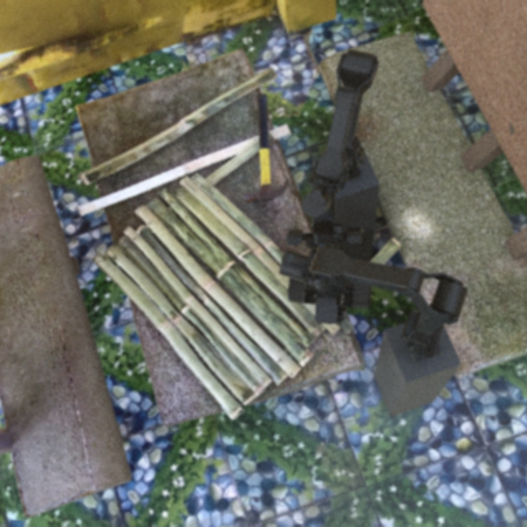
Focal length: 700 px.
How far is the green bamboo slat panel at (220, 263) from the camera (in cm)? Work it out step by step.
Real size ~ 62.4 cm
Endpoints: (166, 188), (299, 370)
Apparent size = sqrt((299 - 166)**2 + (370 - 188)**2) = 225 px
Distance from the camera = focal length * real size / apparent size = 700 * 62.4 / 225 = 194.1 cm
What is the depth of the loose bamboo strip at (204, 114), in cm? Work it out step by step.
Real size ~ 64.1 cm
Endpoints: (83, 182), (276, 74)
Apparent size = sqrt((276 - 83)**2 + (182 - 74)**2) = 221 px
Distance from the camera = focal length * real size / apparent size = 700 * 64.1 / 221 = 203.0 cm
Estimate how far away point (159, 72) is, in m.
2.836
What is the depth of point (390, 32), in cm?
271.1
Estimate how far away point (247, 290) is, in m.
1.811
